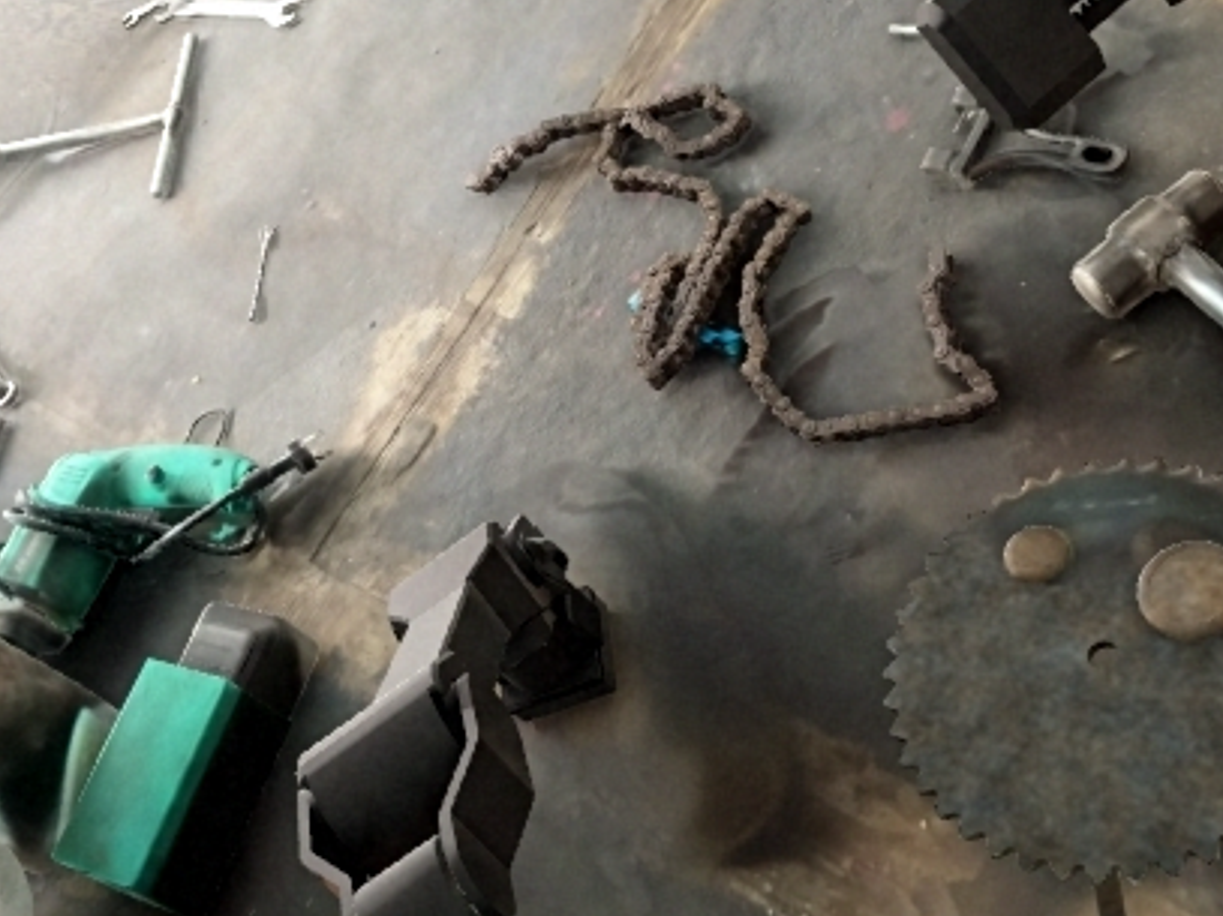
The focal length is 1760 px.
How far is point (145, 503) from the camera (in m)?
1.274
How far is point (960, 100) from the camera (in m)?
1.081
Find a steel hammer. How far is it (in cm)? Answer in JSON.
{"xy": [1167, 241], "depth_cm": 93.7}
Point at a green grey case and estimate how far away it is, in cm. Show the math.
Position in the image: (151, 779)
Edges: (123, 894), (259, 610)
Span in pixels = √((259 - 123)² + (894 - 610)²) = 315 px
True span ≈ 19.3 cm
Depth = focal length · true span / span in pixels = 1760 · 19.3 / 315 = 107.8 cm
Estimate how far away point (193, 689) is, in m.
1.091
